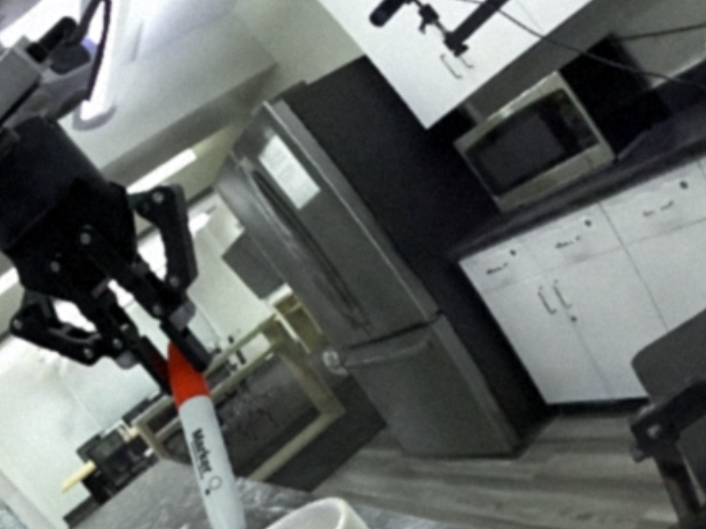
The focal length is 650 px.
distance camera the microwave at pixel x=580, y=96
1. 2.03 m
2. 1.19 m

1. 2.03 m

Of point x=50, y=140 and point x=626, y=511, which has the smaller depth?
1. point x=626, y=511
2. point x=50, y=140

2. point x=50, y=140

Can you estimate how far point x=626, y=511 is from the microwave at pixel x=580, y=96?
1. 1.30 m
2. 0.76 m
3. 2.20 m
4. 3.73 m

1. 1.30 m

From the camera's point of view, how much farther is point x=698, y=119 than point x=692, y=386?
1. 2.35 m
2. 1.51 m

2. 1.51 m

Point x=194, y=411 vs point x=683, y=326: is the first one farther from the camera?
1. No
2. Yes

1. No

